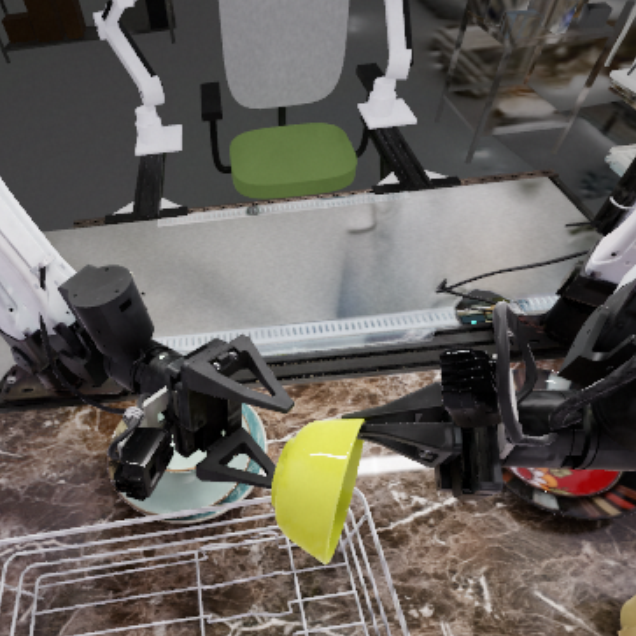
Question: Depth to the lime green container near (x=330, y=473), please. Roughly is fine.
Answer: Around 27 centimeters

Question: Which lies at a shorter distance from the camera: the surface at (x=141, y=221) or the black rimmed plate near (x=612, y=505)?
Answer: The black rimmed plate near (x=612, y=505)

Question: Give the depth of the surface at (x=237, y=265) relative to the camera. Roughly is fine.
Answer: Around 85 centimeters

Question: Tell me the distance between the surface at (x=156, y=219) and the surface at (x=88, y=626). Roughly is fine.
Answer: Around 81 centimeters

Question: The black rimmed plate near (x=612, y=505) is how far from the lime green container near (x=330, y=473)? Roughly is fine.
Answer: Around 44 centimeters

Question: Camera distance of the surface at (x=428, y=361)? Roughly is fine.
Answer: Around 71 centimeters

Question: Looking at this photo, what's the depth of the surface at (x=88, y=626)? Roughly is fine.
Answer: Around 38 centimeters

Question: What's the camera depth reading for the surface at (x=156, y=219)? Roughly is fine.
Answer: Around 95 centimeters

